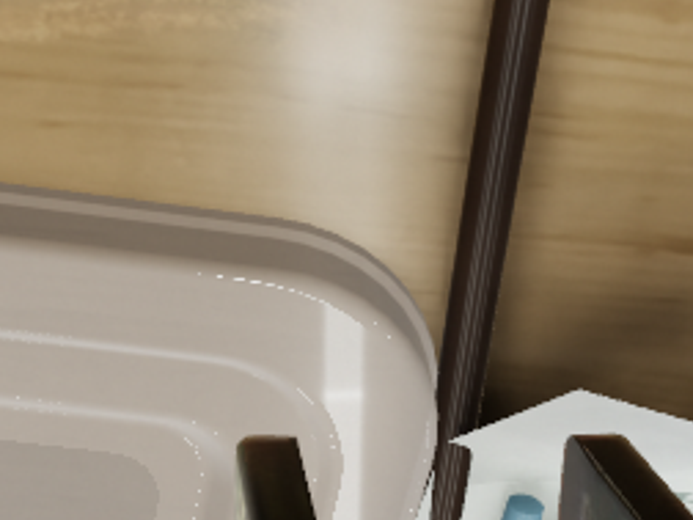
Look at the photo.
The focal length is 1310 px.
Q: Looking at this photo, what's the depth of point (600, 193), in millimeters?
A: Roughly 281 millimeters from the viewpoint.
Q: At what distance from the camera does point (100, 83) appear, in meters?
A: The depth is 0.254 meters.
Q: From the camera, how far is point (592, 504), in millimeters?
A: Maybe 156 millimeters.
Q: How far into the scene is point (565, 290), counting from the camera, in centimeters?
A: It's 29.0 centimeters away.
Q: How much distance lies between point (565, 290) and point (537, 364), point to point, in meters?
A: It comes to 0.019 meters.
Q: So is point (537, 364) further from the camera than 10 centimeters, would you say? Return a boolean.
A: True
